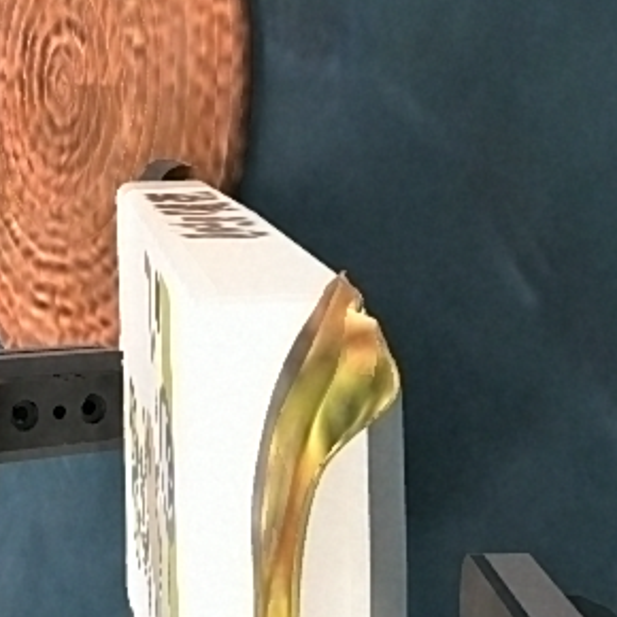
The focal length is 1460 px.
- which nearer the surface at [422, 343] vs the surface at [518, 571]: The surface at [518, 571]
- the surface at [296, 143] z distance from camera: 30.2 cm
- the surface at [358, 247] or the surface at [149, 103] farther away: The surface at [149, 103]
